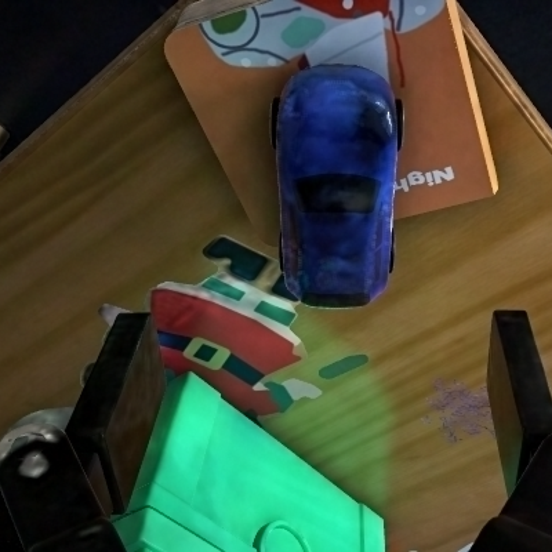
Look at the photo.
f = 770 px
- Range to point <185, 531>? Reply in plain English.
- 25.2 centimetres from the camera.
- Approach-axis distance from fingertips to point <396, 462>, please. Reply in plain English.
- About 9.4 centimetres.
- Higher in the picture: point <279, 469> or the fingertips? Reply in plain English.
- The fingertips are higher in the picture.
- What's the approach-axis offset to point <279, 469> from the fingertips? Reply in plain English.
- Estimated 7.9 centimetres.
